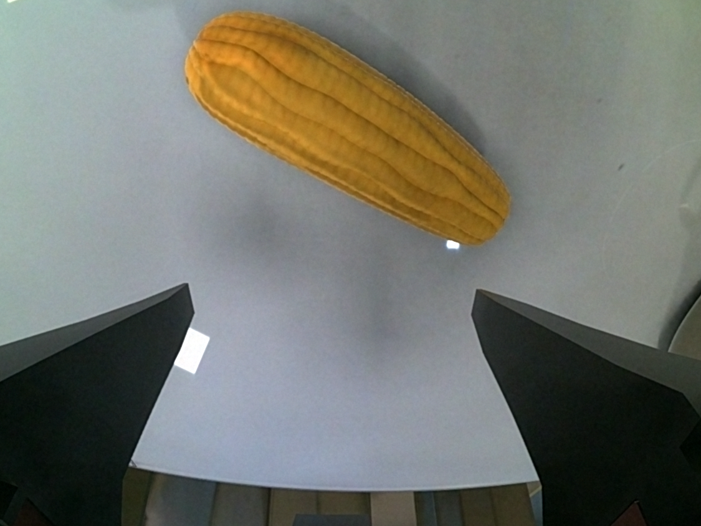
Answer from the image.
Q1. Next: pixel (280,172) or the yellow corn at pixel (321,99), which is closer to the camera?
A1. yellow corn at pixel (321,99)

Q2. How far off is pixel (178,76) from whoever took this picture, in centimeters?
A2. 17.6

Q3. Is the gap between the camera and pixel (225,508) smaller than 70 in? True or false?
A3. True

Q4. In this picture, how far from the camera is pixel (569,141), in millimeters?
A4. 204

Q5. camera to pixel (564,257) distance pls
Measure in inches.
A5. 10.1

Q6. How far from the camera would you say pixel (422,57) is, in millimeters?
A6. 176

